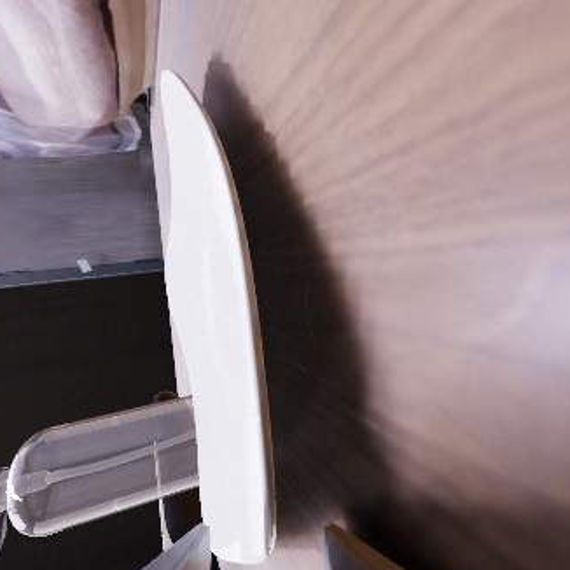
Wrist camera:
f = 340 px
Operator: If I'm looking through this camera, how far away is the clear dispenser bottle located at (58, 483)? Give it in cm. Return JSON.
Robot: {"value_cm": 23.5}
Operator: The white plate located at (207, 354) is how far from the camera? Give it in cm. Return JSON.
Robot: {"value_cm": 24.1}
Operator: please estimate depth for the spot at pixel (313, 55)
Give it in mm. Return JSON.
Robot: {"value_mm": 76}
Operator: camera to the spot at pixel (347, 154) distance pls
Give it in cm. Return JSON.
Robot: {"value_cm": 7.1}
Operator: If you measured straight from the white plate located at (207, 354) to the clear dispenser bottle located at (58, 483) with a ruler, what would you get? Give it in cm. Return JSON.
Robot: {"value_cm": 13.2}
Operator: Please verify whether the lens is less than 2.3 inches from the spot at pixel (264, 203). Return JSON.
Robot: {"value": false}
